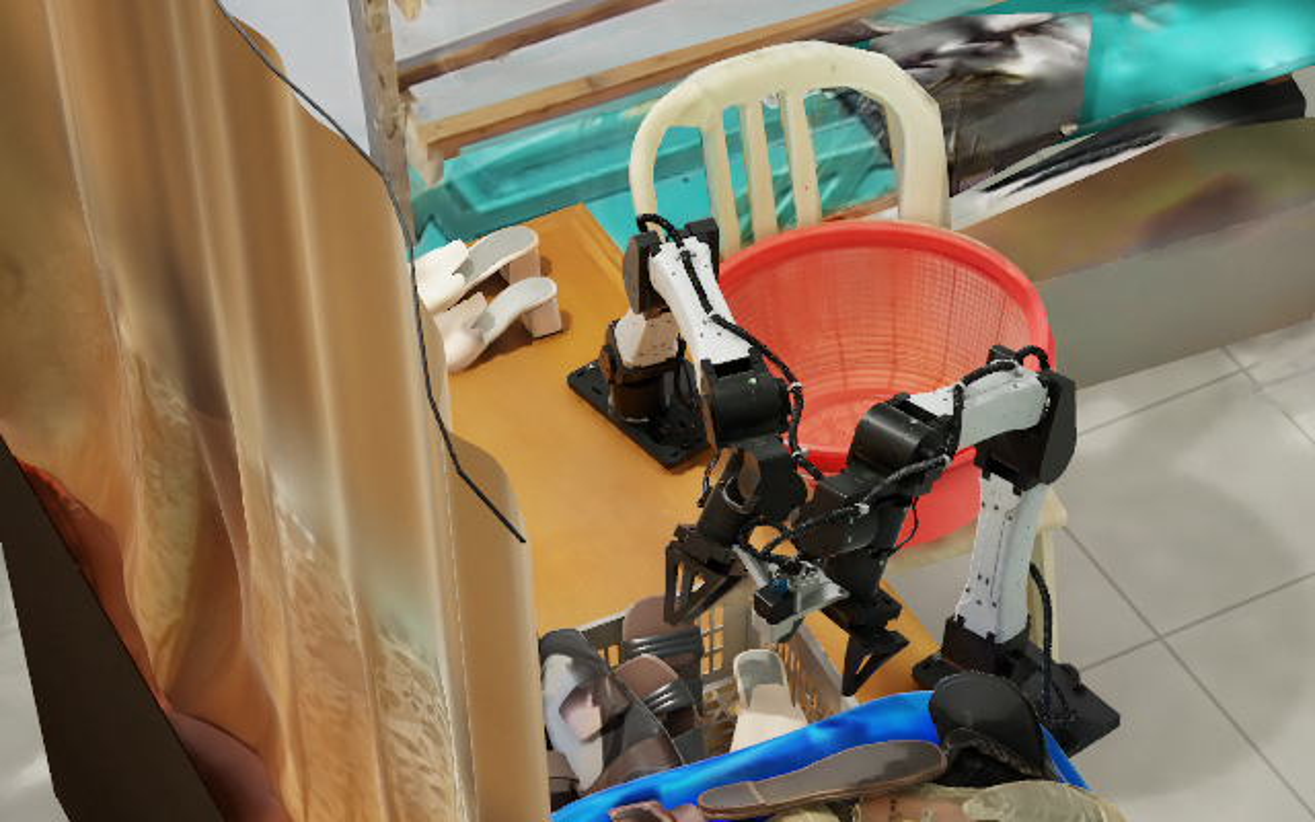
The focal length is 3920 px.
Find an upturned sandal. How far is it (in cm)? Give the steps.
Location: (796, 786)
Edges: (698, 802), (944, 755)
Size in pixels = sqrt((944 - 698)^2 + (802 - 755)^2) = 250 px
True size ≈ 24.5 cm
Distance = focal length * true size / size in pixels = 3920 * 24.5 / 250 = 384.2 cm
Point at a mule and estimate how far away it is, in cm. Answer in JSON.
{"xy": [471, 323], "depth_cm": 462.3}
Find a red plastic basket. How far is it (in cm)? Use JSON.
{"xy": [1020, 331], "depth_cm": 490.1}
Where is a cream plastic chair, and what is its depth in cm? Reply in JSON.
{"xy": [863, 68], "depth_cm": 490.7}
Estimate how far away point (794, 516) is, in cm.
371.4
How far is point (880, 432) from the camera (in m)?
3.728
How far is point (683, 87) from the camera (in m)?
4.844
